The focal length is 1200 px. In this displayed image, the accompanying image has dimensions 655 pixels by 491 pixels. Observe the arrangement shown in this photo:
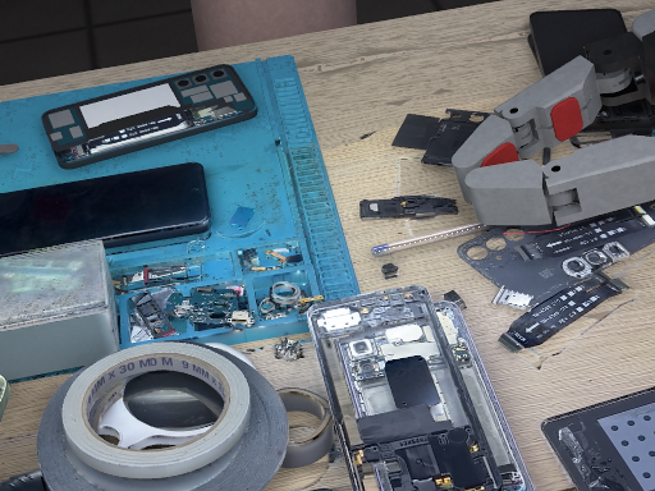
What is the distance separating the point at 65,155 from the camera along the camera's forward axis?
89.9 centimetres

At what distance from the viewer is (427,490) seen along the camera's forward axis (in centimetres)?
62.8

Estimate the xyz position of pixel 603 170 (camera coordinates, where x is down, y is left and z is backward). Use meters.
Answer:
(-0.046, -0.169, -0.738)

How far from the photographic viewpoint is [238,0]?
1067 mm

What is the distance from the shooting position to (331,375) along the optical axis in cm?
69.3

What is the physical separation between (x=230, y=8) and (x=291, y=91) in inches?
6.36

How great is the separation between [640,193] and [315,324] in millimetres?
219

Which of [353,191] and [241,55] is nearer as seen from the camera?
[353,191]

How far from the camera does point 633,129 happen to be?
34.98 inches

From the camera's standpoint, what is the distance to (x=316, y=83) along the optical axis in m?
0.97

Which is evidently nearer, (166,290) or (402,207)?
(166,290)

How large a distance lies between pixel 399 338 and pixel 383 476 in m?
0.10

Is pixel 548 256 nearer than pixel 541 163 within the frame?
Yes

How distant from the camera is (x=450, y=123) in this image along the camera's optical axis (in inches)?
35.71

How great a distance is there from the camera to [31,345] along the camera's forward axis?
70.7 centimetres

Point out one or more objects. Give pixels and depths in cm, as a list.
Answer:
- open phone [99, 123]: 92.6 cm
- black speaker module [389, 211]: 83.1 cm
- tape roll [210, 363]: 69.8 cm

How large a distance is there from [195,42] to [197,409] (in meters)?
1.89

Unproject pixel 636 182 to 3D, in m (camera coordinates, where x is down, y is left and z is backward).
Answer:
(-0.039, -0.191, -0.744)
